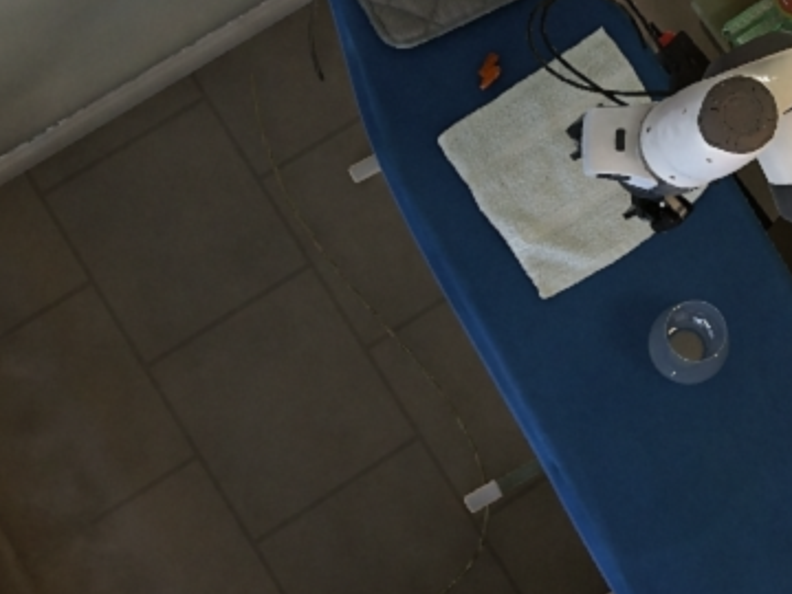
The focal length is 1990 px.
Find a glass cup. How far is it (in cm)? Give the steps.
Pixel: (700, 337)
Opposite edges: (688, 301), (688, 385)
Size in pixels = 385 − 301 = 84 px
Physical size ≈ 9.8 cm
Depth = focal length × physical size / size in pixels = 1990 × 9.8 / 84 = 232.2 cm
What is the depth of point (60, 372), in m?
3.056
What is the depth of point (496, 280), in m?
2.230
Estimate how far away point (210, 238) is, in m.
3.122
